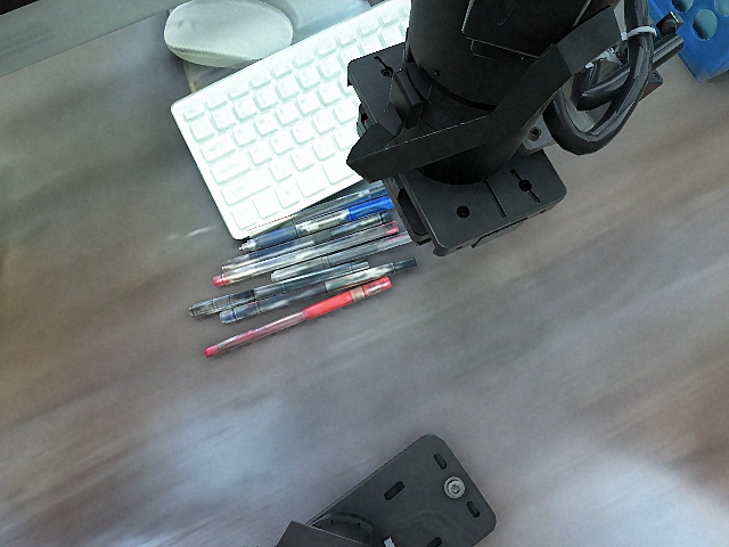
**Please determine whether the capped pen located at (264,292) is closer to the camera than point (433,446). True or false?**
False

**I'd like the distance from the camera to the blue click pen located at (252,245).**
~362 millimeters

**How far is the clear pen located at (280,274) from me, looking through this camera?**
~355 millimeters

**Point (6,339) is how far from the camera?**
~361 millimeters

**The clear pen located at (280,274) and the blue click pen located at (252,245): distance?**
~33 millimeters

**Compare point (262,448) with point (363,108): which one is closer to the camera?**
Point (363,108)

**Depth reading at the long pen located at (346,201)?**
~367 millimeters

